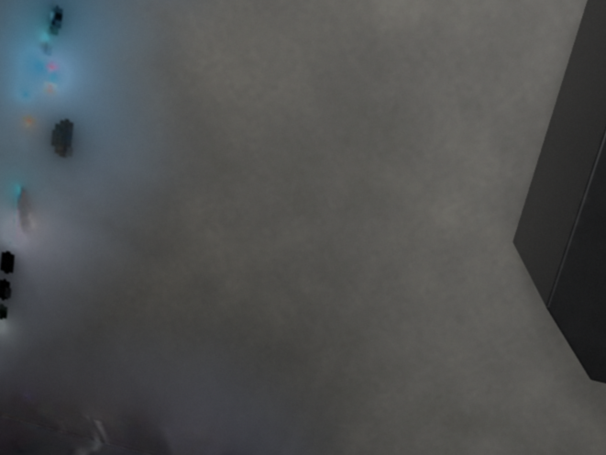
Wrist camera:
(1) Say the depth of the spot at x=597, y=229.
[A] 692 mm
[B] 387 mm
Solution: [A] 692 mm
(2) Estimate how far from the lens the spot at x=578, y=51 is.
[A] 817 mm
[B] 1768 mm
Solution: [A] 817 mm
(3) The spot at x=551, y=155: more than 1200 mm from the lens or not?
[A] Yes
[B] No
Solution: [B] No
(4) Is the spot at x=598, y=367 nearer than 2000 mm to the camera or not?
[A] No
[B] Yes
Solution: [B] Yes
(5) Please compare the spot at x=582, y=296 and the spot at x=583, y=30 and say which is nearer to the camera.
[A] the spot at x=582, y=296
[B] the spot at x=583, y=30
Solution: [A] the spot at x=582, y=296
